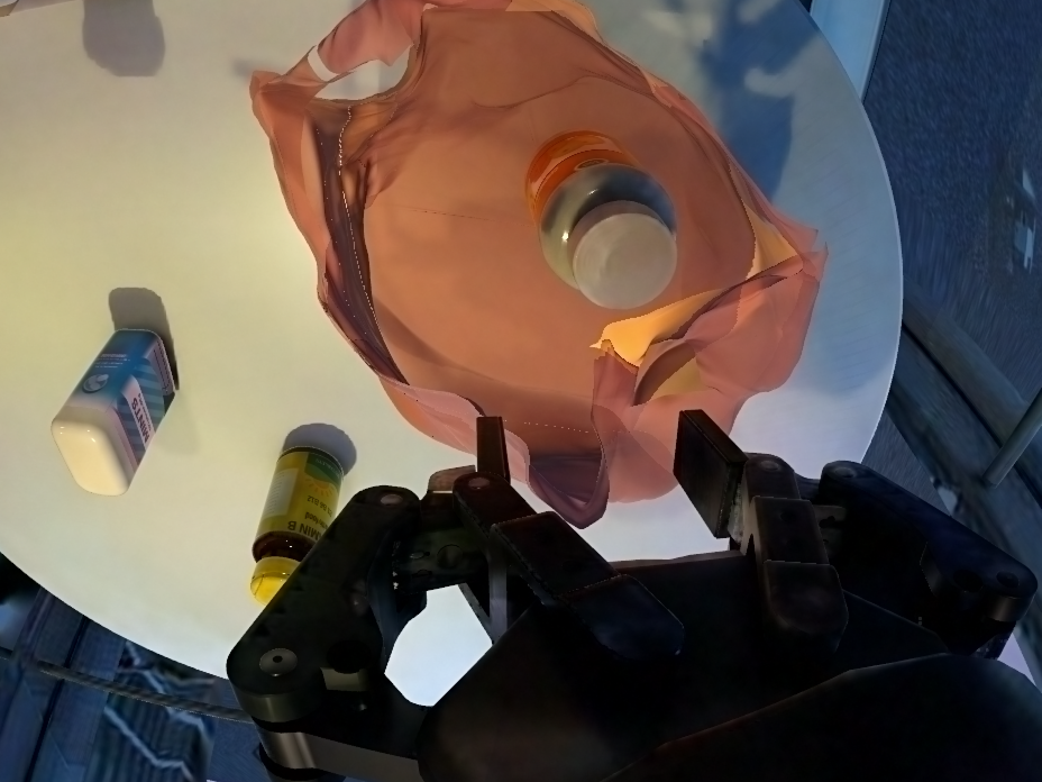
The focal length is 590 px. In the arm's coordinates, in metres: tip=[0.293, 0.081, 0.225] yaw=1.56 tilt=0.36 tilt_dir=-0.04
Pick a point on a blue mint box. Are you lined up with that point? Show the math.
Blue mint box: at (120, 403)
Where the gripper would land: (535, 218)
Error right in the picture ≈ -0.229 m
Error up in the picture ≈ -0.061 m
Picture right, in the arm's axes = (cos(yaw), sin(yaw)) = (cos(1.56), sin(1.56)) = (0.011, 1.000)
Picture up, in the arm's axes = (-sin(yaw), cos(yaw)) = (-1.000, 0.011)
Move = error right · picture right + error up · picture up = -0.229 · (0.011, 1.000) + (-0.061) · (-1.000, 0.011) = (0.058, -0.230) m
New position = tip + move = (0.293, 0.081) + (0.058, -0.230) = (0.351, -0.149) m
Length of the move = √(0.058² + (-0.230)²) = 0.237 m
Lined up (within 0.02 m)? 0.237 ≥ 0.02, so no
